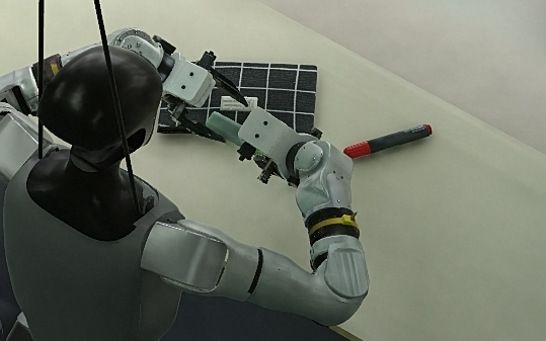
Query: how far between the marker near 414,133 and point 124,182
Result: 0.6 m
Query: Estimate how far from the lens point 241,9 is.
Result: 3.1 m
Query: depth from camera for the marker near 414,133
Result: 2.9 m
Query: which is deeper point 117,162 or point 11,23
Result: Point 11,23
